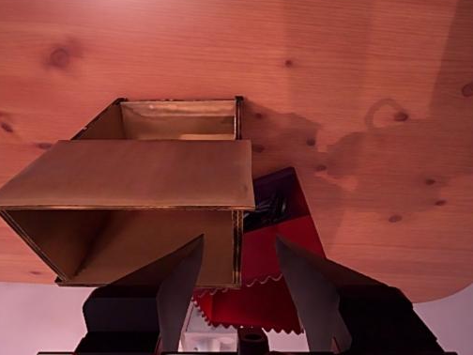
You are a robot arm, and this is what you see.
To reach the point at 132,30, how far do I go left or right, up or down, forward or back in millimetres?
Left: 108 mm, up: 163 mm and forward: 121 mm

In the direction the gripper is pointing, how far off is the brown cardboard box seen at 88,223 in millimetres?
44 mm

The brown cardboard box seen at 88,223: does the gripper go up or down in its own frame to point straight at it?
Down

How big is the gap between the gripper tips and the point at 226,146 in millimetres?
70 mm

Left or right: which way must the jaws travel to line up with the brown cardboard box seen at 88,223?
Left

